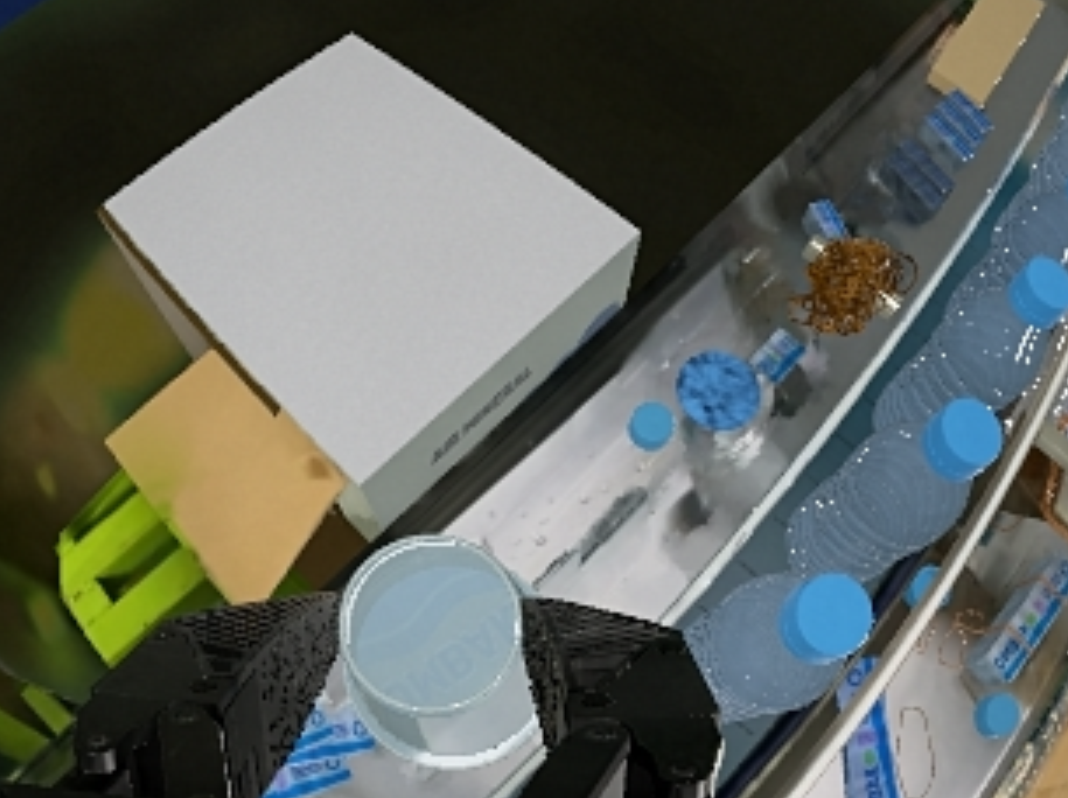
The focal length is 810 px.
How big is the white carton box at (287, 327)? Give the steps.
Real size ≈ 37.4 cm
Edge pixels: (129, 474), (500, 130)
Size in pixels = √((500 − 129)² + (474 − 130)²) = 506 px
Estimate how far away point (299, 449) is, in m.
0.485
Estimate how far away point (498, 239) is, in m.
0.539
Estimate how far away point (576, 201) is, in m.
0.555
